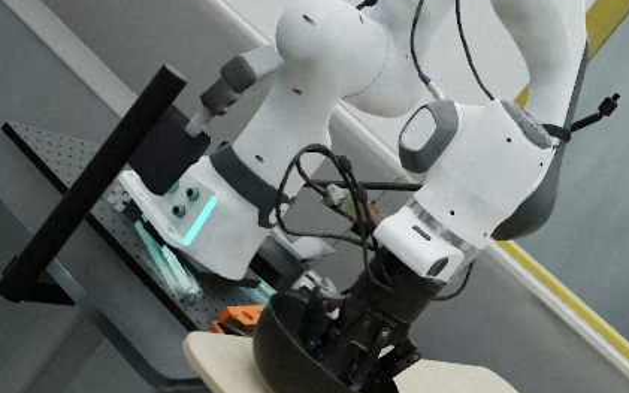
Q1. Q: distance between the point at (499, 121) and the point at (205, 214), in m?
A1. 0.5m

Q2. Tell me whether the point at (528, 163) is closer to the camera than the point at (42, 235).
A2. yes

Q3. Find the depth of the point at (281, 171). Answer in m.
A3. 1.5m

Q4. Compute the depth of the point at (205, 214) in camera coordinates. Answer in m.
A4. 1.5m

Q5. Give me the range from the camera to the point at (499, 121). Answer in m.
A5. 1.1m

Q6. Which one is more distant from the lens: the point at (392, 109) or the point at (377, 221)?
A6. the point at (392, 109)

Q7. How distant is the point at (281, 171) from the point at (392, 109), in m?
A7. 0.2m

